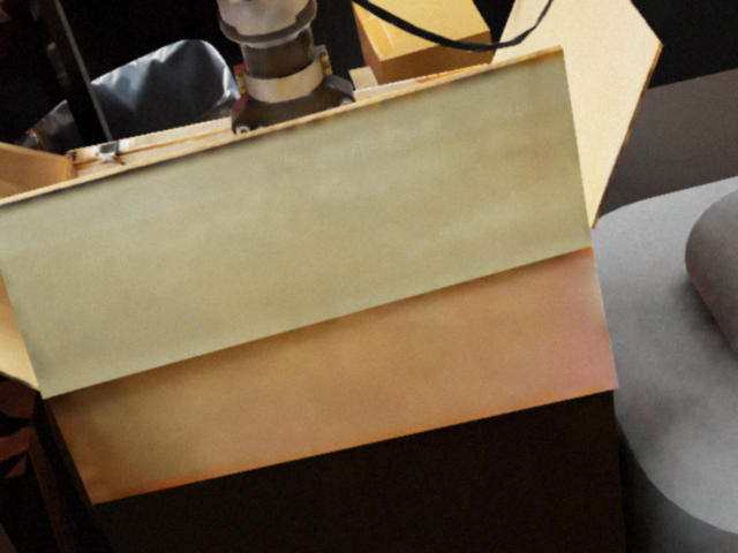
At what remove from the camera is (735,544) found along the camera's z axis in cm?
111.0

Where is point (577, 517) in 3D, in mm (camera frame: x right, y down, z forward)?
(181, 210, 1049)

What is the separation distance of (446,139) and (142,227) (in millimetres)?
217

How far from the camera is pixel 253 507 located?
3.238ft

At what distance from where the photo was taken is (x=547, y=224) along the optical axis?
88.4cm

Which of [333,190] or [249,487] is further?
[249,487]

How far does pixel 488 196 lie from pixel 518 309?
0.106 m

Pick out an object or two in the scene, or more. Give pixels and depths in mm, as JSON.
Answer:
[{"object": "cardboard packing box", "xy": [336, 290], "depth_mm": 884}]

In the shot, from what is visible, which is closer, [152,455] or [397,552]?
[152,455]

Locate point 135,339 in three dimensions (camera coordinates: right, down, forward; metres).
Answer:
(-0.169, 0.046, 0.877)

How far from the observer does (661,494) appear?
1160mm

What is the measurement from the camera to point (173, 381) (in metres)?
0.911

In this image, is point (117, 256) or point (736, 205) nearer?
point (117, 256)

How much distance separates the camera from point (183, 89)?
77.26 inches

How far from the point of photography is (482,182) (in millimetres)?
853

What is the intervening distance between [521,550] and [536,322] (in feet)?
0.816

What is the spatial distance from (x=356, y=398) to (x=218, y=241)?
0.590 feet

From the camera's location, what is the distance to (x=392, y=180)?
0.839 meters
